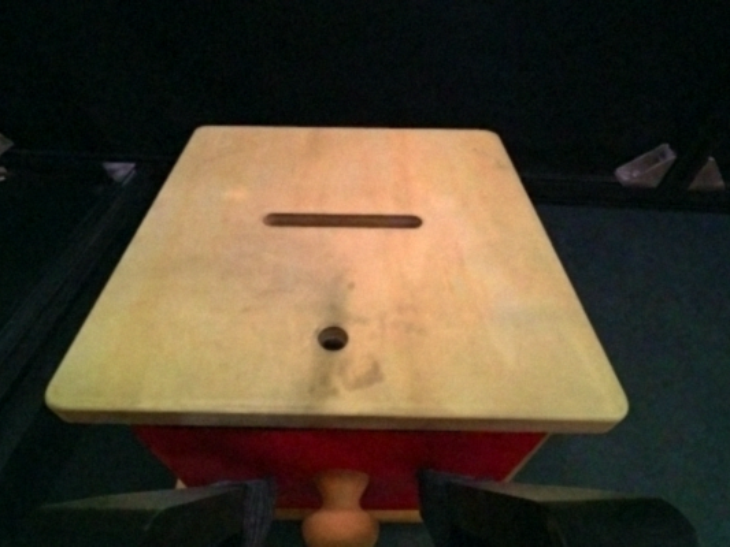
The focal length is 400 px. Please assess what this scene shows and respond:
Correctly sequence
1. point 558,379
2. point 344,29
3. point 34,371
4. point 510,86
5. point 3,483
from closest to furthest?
1. point 558,379
2. point 3,483
3. point 34,371
4. point 344,29
5. point 510,86

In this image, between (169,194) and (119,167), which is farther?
(119,167)

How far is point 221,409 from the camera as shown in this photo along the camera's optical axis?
0.098 meters

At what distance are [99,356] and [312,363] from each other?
58 mm

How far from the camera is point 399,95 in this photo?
309 millimetres

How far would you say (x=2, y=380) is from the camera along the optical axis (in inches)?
8.22

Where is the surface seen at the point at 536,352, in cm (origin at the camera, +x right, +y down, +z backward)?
(4.7, 2.2, -11.4)

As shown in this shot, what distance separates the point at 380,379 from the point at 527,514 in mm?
46

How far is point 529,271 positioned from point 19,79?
40.3cm

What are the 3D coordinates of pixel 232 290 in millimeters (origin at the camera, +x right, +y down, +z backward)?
(-42, 5, -124)

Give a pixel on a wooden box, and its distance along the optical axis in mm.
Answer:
(396,309), 122 mm

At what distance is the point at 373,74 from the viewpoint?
0.979 ft

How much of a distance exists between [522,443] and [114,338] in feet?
0.391

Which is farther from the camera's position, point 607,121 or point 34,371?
point 607,121

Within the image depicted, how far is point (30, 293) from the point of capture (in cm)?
23.5

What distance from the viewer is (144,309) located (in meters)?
0.118

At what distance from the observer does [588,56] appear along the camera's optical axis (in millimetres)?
286

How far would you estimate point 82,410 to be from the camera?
0.317ft
